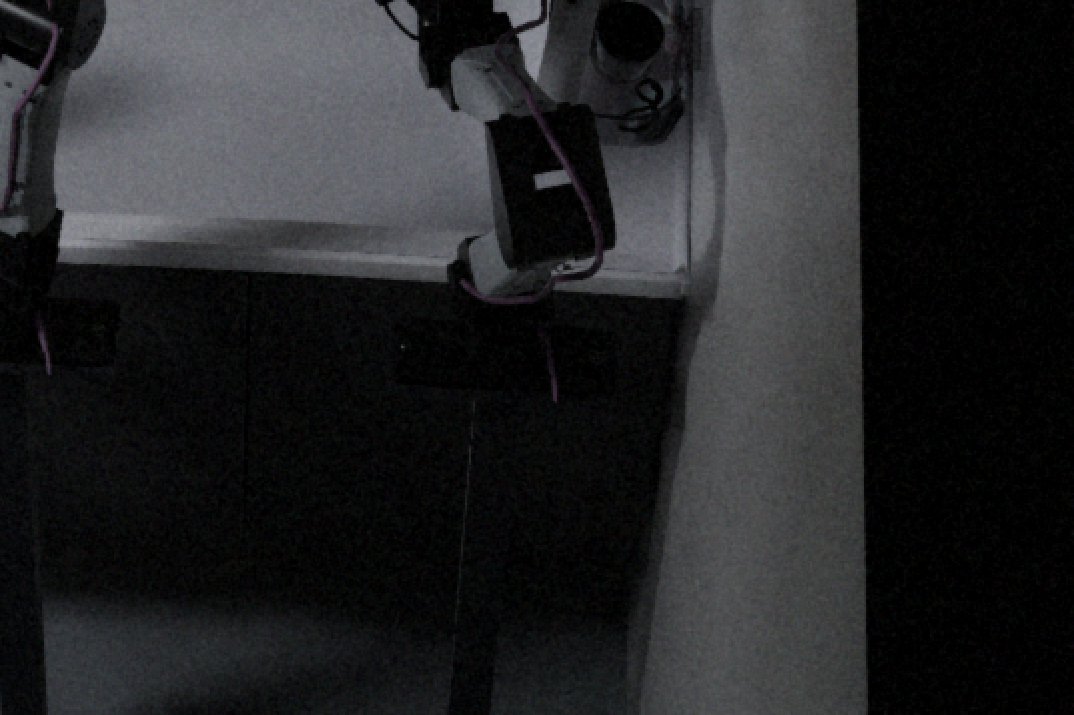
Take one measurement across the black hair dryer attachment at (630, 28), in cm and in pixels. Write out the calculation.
Physical size ≈ 6.9 cm
Endpoints: (630, 2), (630, 75)
Size in the image = 75 - 2 = 73 px
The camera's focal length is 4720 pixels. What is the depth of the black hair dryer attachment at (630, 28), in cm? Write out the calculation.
Depth = focal length · physical size / size in the image = 4720 · 6.9 / 73 = 446.1 cm
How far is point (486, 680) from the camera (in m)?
4.744
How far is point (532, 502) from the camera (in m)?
4.713
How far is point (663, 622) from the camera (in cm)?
448.8
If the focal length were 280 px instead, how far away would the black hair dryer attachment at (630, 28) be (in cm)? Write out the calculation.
Depth = focal length · physical size / size in the image = 280 · 6.9 / 73 = 26.5 cm
